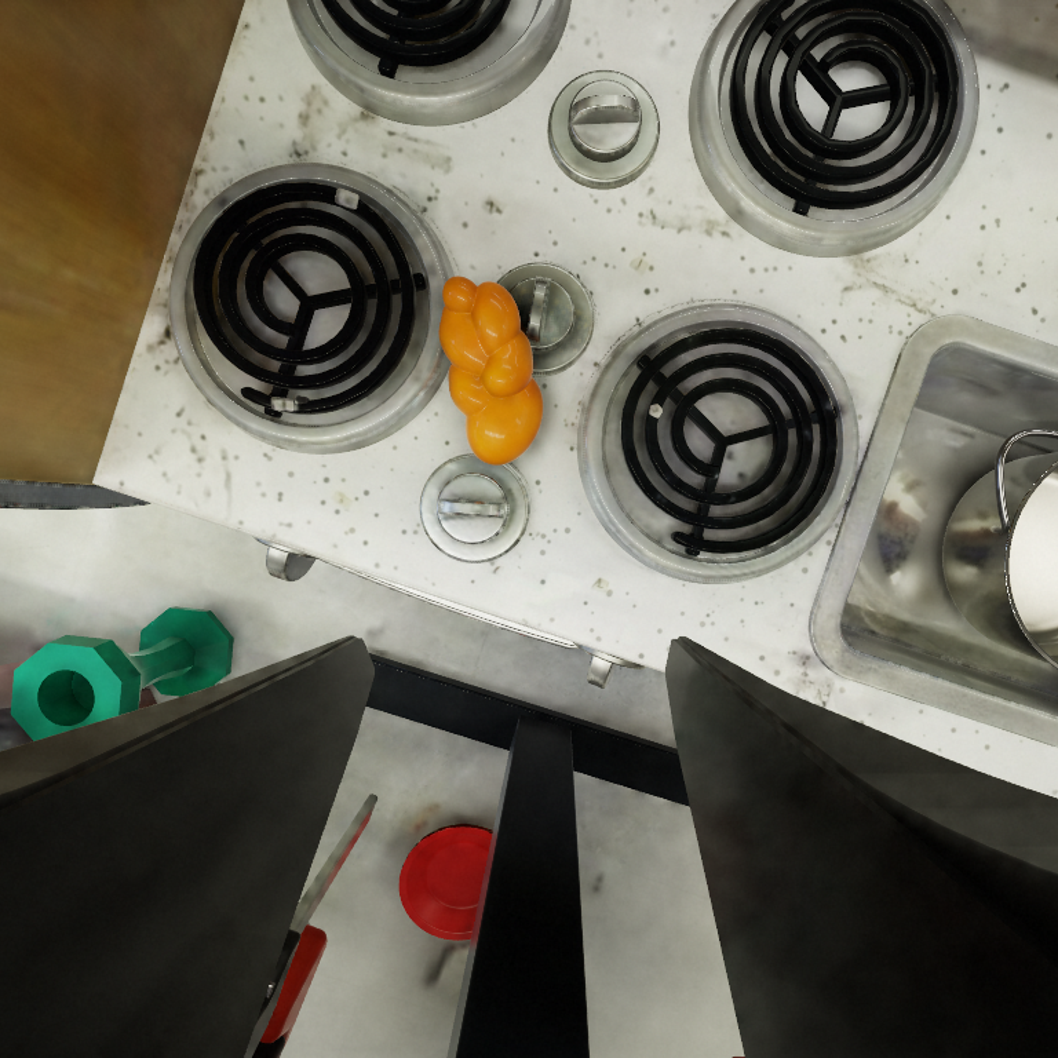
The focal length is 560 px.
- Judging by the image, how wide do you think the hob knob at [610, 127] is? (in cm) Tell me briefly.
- The hob knob at [610, 127]: about 3.4 cm.
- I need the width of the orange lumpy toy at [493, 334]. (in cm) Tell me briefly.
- Best guess: 3.9 cm.
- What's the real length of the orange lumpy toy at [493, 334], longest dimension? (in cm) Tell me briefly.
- It's 7.9 cm long.
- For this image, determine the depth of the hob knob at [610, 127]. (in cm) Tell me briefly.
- Its depth is about 25.7 cm.
